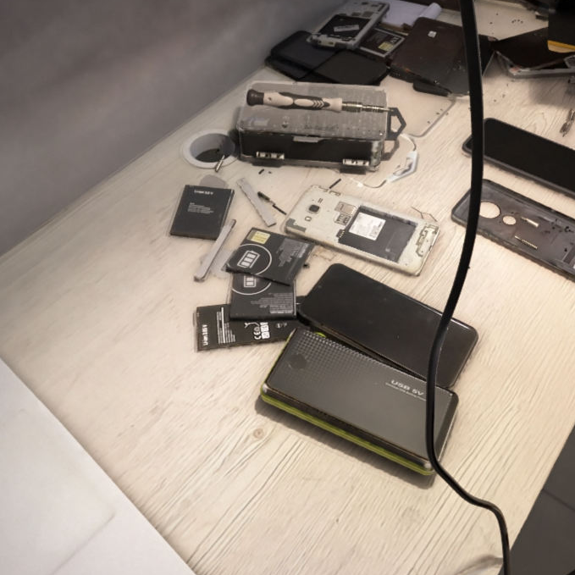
(1) what's the real distance the dark grey battery at 268,256 to the white open phone at 326,225
(in millimetres) Answer in a sentence.
Solution: The white open phone at 326,225 lies at a distance from the dark grey battery at 268,256 of about 71 millimeters.
(2) From the camera's viewpoint, is the surface at 68,443 closer in than the white open phone at 326,225? Write 1 for yes and 0 for no.
Solution: 1
(3) Relative to the camera, is the surface at 380,383 farther off than the dark grey battery at 268,256? Write 1 for yes and 0 for no.
Solution: 0
